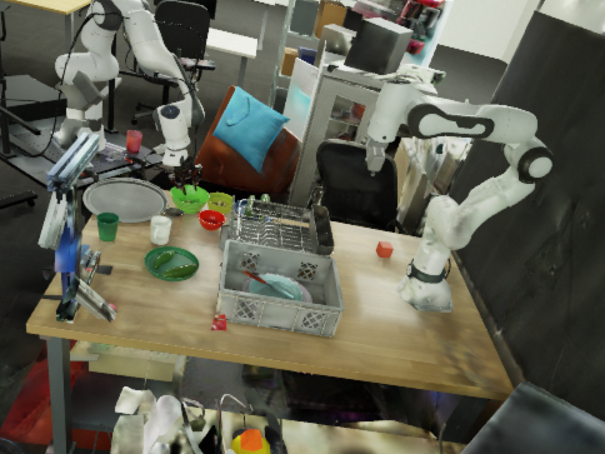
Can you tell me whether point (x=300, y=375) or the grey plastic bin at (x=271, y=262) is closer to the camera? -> The grey plastic bin at (x=271, y=262)
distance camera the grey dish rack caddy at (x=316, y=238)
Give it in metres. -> 1.79 m
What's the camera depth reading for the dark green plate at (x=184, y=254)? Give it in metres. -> 1.76 m
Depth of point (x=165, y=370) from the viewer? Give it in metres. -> 1.99 m
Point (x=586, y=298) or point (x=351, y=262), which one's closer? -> Point (x=586, y=298)
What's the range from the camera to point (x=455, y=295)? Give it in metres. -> 1.98 m
